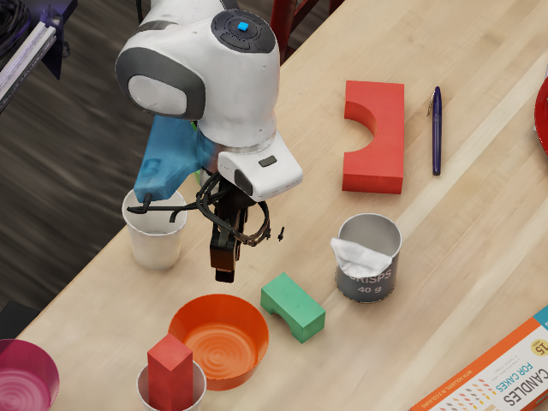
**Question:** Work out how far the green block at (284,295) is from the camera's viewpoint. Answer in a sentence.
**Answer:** I'd say 258 centimeters.

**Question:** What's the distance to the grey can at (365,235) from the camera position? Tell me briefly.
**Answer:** Maybe 263 centimeters.

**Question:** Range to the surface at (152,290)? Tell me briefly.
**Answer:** Somewhere near 263 centimeters.

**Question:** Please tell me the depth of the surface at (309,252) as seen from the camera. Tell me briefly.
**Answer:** Maybe 267 centimeters.

